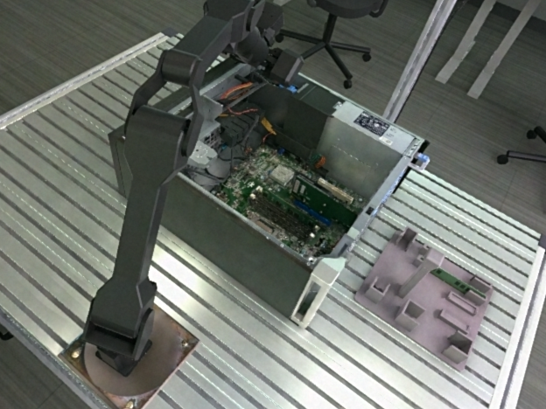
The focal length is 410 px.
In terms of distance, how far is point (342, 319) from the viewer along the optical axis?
766 millimetres

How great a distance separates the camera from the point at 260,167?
0.94 metres

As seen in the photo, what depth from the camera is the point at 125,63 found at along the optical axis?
44.50 inches

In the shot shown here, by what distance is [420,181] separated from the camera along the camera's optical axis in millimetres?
1020

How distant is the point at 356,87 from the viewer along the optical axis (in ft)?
8.47

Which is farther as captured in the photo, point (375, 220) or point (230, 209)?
point (375, 220)

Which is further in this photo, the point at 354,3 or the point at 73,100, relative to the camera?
the point at 354,3

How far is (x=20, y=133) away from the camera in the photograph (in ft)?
2.99

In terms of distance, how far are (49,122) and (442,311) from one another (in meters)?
0.95

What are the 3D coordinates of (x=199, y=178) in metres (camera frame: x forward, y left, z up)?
(0.903, 0.161, 0.057)

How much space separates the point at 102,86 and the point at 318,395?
0.88m

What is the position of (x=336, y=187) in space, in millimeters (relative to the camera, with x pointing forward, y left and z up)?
(935, -141, 38)

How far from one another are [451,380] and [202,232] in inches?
20.02

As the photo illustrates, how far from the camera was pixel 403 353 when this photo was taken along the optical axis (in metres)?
0.75

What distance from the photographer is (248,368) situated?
69.7 centimetres

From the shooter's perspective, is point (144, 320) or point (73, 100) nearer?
point (144, 320)

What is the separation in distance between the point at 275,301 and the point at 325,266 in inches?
6.03

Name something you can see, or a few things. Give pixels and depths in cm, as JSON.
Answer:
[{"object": "parts holder tray", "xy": [434, 322], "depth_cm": 78.7}, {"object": "green memory module", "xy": [463, 286], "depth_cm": 82.3}]
